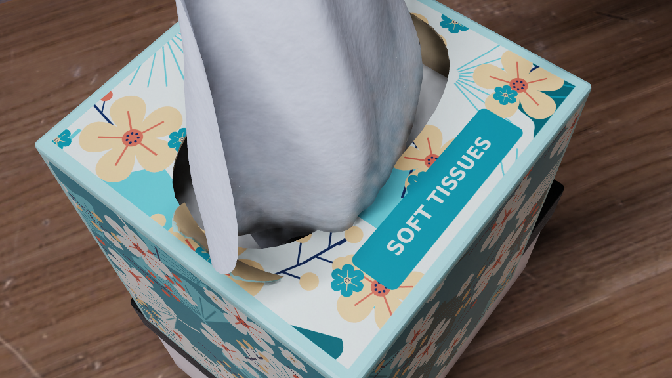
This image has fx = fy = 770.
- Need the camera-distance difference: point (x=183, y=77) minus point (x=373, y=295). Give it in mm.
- ~36 mm
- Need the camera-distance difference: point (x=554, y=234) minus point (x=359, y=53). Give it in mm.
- ~263 mm
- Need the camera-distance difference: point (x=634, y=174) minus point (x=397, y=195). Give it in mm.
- ~251 mm
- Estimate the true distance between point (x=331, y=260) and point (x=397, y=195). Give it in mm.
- ~25 mm
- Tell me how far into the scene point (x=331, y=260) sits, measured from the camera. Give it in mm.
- ~191 mm
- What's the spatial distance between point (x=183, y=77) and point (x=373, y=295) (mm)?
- ~86 mm
